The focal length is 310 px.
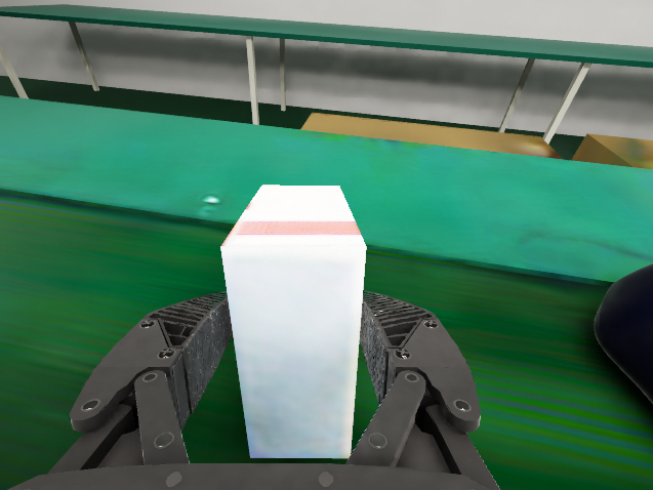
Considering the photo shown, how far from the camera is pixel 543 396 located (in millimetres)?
268

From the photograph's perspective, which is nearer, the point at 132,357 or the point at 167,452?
the point at 167,452

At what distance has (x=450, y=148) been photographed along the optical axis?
0.664 meters

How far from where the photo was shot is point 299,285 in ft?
0.447

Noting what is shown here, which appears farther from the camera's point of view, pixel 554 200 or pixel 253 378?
pixel 554 200

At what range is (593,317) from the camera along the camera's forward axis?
0.340 meters

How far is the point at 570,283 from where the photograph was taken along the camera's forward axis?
0.378 metres

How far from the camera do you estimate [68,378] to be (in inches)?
9.71

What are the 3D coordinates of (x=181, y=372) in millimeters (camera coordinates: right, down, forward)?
(-49, 43, 103)

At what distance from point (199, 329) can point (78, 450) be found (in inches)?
1.91

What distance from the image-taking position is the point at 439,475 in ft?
0.164

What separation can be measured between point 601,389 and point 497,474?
0.443ft

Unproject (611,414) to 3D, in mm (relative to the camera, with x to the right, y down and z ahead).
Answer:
(230, 138, 261)

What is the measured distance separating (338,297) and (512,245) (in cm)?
36.3

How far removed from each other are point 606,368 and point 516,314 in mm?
80

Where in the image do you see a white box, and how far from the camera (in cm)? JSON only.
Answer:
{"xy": [286, 239], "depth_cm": 13.6}

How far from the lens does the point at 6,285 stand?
0.314 meters

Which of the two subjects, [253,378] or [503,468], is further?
[503,468]
